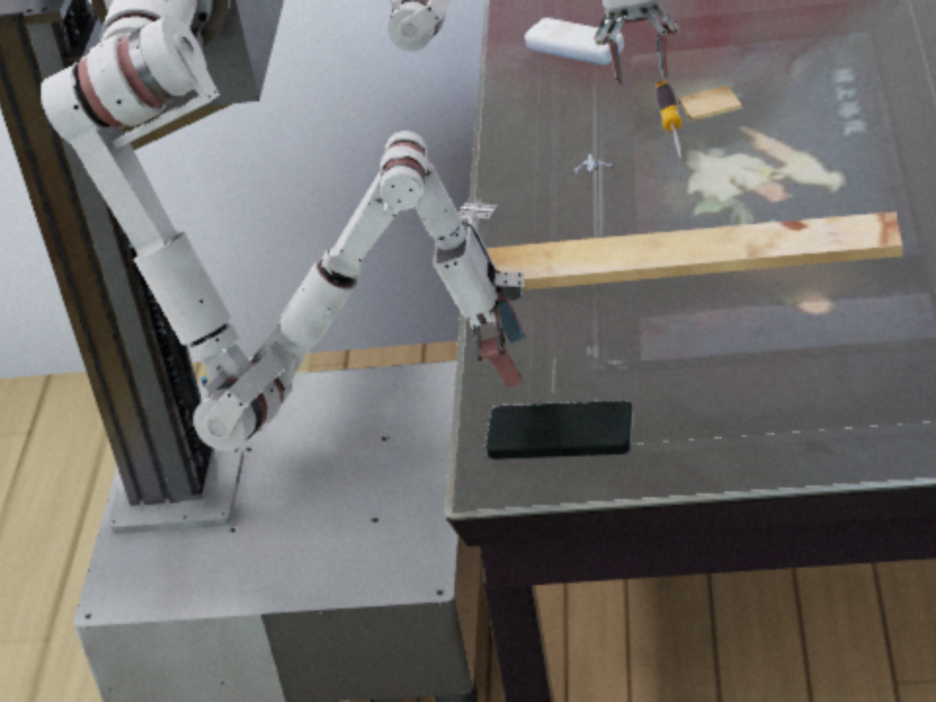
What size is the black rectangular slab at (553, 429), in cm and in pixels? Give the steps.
True size ≈ 17.4 cm
Endpoints: (487, 432), (631, 427)
Size in the image = √((631 - 487)² + (432 - 427)²) = 144 px
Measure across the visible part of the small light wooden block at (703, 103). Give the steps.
True size ≈ 7.8 cm
Endpoints: (684, 109), (734, 96)
Size in the image = √((734 - 684)² + (109 - 96)²) = 52 px
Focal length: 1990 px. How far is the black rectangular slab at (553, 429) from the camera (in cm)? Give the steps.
Distance from the camera = focal length · true size / size in the image = 1990 · 17.4 / 144 = 240.5 cm
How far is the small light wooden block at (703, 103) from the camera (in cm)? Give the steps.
Distance from the camera = focal length · true size / size in the image = 1990 · 7.8 / 52 = 298.5 cm
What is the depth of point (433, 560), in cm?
290.8
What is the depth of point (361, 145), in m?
3.706
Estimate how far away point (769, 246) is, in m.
2.634
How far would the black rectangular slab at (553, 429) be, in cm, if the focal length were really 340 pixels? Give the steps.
Distance from the camera = focal length · true size / size in the image = 340 · 17.4 / 144 = 41.1 cm
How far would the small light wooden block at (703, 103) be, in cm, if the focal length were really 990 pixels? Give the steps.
Distance from the camera = focal length · true size / size in the image = 990 · 7.8 / 52 = 148.5 cm
